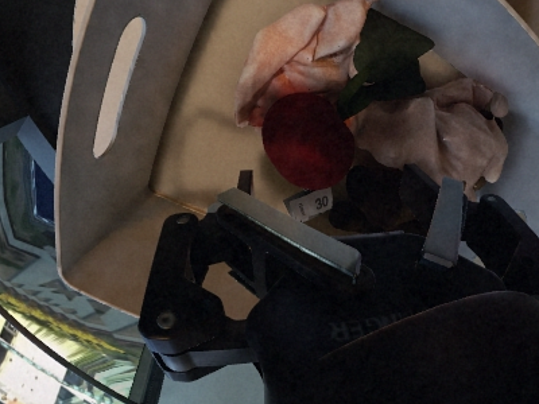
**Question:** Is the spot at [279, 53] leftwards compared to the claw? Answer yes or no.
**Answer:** Yes

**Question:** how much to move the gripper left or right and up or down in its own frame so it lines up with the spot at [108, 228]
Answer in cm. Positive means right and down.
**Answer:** -18.0, 7.4

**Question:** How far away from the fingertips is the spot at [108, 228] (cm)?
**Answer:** 19.9

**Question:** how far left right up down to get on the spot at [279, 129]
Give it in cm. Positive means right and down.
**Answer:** -2.7, -1.5

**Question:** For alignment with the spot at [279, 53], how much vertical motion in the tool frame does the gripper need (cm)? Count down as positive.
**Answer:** -6.6

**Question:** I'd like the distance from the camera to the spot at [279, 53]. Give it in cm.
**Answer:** 19.8

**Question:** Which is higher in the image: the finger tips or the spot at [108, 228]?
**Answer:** The finger tips

